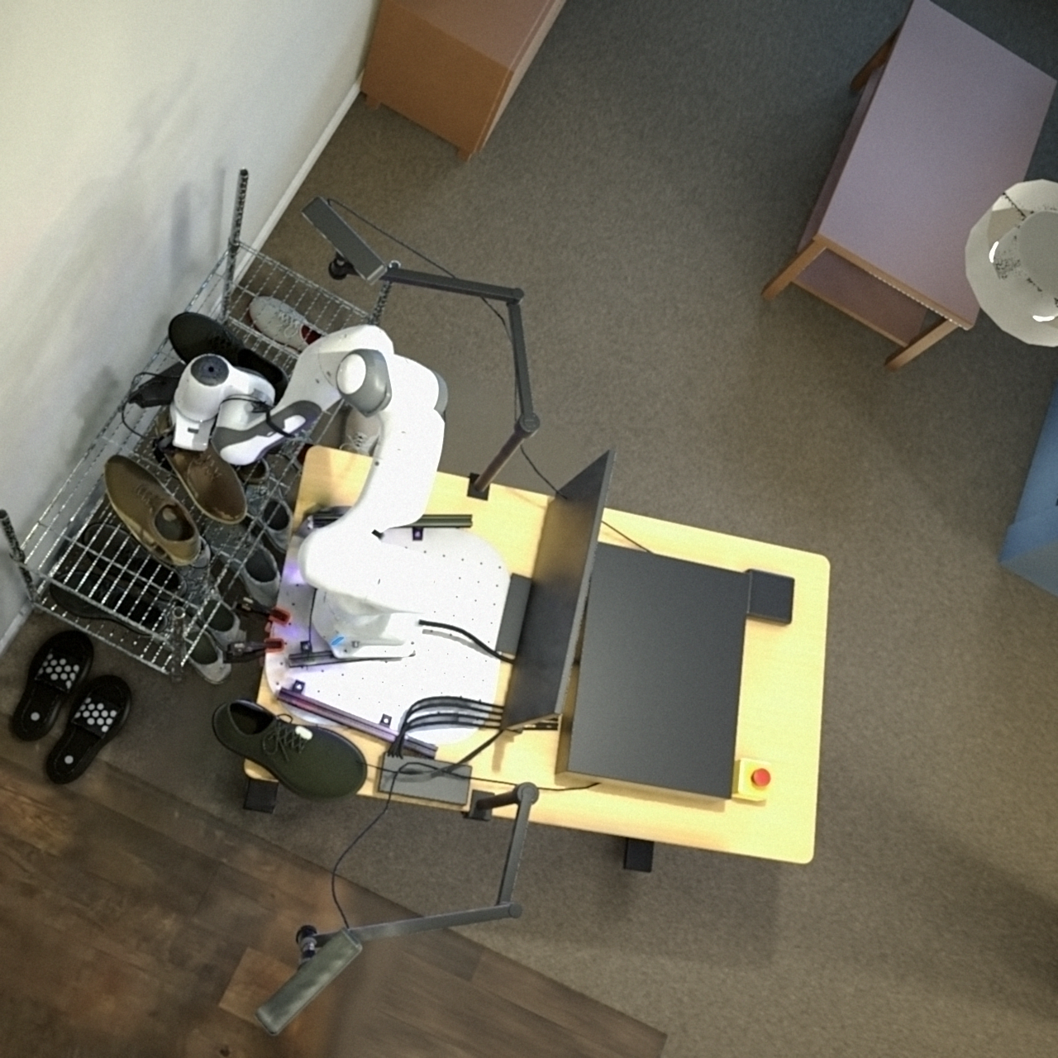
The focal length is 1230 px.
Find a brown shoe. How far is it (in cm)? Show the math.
Pixel: (135, 488)
Edge pixels: (135, 537), (180, 500)
Span in pixels = √((180 − 135)² + (537 − 500)²) = 58 px
Actual span ≈ 12.3 cm
Distance = focal length × actual span / span in pixels = 1230 × 12.3 / 58 = 260.8 cm
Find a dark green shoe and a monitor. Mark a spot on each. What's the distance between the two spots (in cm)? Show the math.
Dark green shoe: at (260, 736), depth ≈ 227.9 cm
Monitor: at (554, 600), depth ≈ 237.2 cm
Difference in the image plane ≈ 59.9 cm
Depth difference = 237.2 − 227.9 = 9.3 cm
Straight-line distance = √(difference in the image plane² + depth difference²) = √(59.9² + 9.3²) = 60.6 cm
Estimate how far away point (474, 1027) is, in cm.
316.3
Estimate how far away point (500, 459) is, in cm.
241.7
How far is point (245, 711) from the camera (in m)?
2.338
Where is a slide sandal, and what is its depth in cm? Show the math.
Pixel: (44, 708)
Edge pixels: (15, 734), (83, 633)
Span in pixels = √((83 − 15)² + (734 − 633)²) = 122 px
Actual span ≈ 29.1 cm
Distance = focal length × actual span / span in pixels = 1230 × 29.1 / 122 = 293.4 cm
